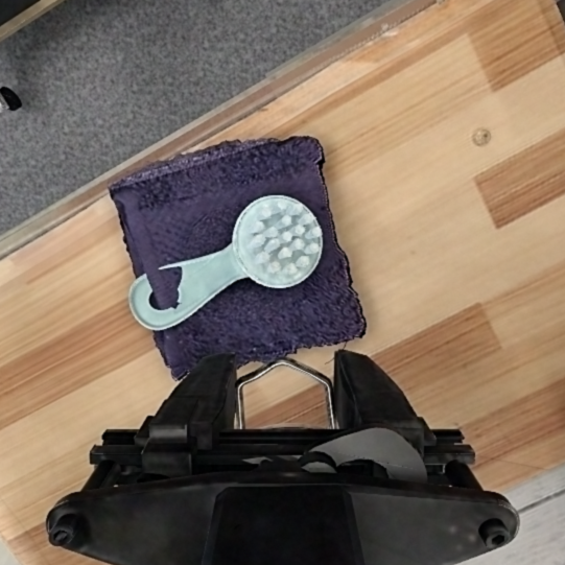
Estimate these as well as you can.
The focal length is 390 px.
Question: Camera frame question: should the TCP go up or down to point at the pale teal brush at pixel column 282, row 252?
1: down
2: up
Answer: 2

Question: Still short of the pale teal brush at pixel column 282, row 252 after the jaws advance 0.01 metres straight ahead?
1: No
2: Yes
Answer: 2

